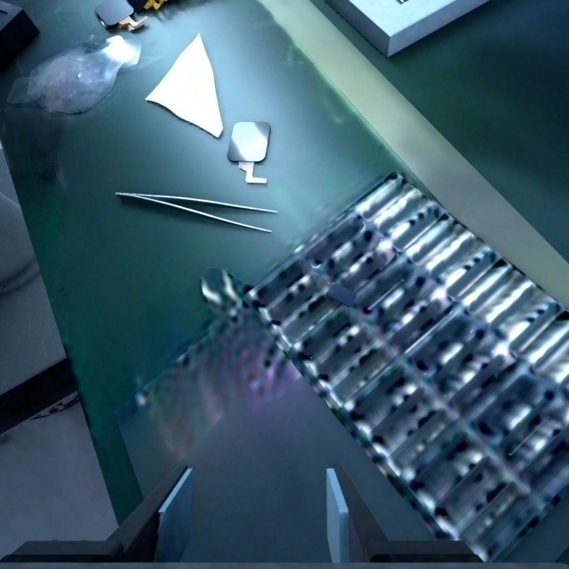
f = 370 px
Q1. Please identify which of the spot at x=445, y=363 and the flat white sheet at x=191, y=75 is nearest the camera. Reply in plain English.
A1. Weighing the spot at x=445, y=363 against the flat white sheet at x=191, y=75 for camera distance, the nearer is the spot at x=445, y=363.

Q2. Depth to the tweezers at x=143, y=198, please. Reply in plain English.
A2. The tweezers at x=143, y=198 have a depth from the camera of 314 millimeters.

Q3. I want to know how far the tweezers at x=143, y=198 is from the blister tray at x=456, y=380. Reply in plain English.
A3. As the crow flies, the tweezers at x=143, y=198 to the blister tray at x=456, y=380 is 276 millimeters.

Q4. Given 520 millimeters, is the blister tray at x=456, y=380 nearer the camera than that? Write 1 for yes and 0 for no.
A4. 1

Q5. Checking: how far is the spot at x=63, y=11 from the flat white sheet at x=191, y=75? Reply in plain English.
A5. The real-world distance between the spot at x=63, y=11 and the flat white sheet at x=191, y=75 is approximately 217 millimeters.

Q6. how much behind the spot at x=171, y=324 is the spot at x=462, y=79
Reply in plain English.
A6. The camera's distance to the spot at x=462, y=79 is greater than its distance to the spot at x=171, y=324 by 57 millimeters.

